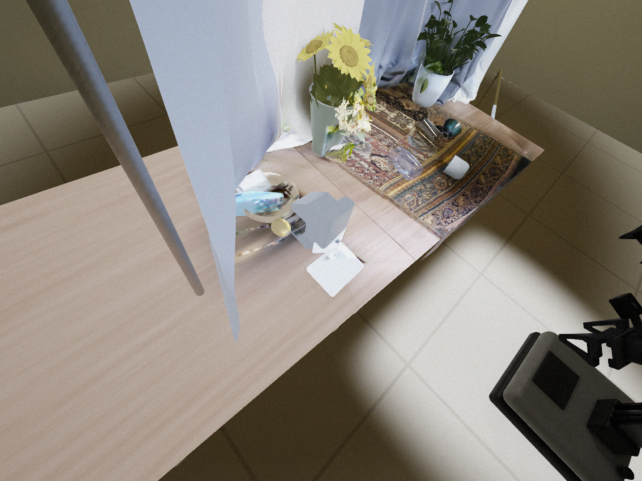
[request] Which sits further from the lens, the blue packet located at [242, 199] or the potted plant located at [427, 80]?
A) the blue packet B) the potted plant
[reply] B
[request] Depth estimate for the flat white square located at [340, 267], please.
A) 52.1 cm B) 35.9 cm C) 109.9 cm D) 75.7 cm
[reply] D
[request] depth from camera for the grey angular block located at [335, 218]
A) 124.1 cm B) 65.0 cm
[reply] B
[request] How far off is the white cup located at [454, 166] from whoever took this picture?
A) 100.6 cm B) 214.5 cm
[reply] A
